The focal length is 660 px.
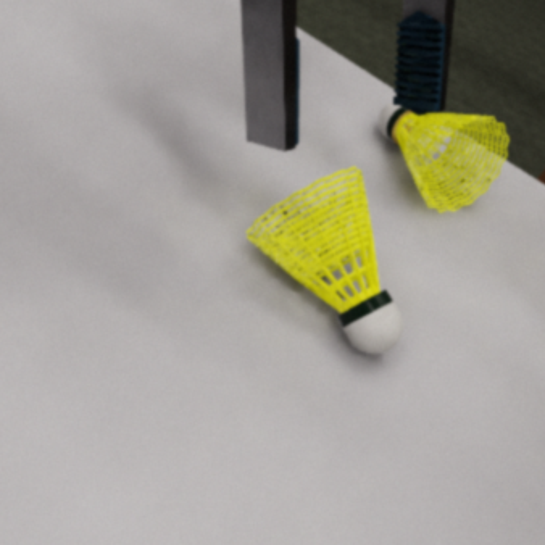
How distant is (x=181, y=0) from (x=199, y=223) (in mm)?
227

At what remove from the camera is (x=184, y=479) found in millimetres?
255

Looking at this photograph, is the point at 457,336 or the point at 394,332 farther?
the point at 457,336

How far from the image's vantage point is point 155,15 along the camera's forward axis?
17.74 inches

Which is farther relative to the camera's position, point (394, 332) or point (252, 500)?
point (394, 332)

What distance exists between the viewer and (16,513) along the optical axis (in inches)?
8.96

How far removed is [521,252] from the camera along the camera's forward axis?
16.43 inches

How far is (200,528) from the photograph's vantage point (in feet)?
0.81

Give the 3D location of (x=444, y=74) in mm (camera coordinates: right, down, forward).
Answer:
(81, -93, 308)

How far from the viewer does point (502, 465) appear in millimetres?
312

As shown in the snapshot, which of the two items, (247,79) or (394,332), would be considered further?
(394,332)

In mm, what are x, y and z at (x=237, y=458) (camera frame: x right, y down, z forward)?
(-14, 70, 268)

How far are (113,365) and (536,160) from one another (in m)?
1.70

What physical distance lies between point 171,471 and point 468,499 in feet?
0.41

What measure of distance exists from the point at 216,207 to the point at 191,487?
148 millimetres

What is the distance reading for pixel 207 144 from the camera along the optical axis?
1.249 feet

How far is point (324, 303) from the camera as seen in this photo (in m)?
0.34

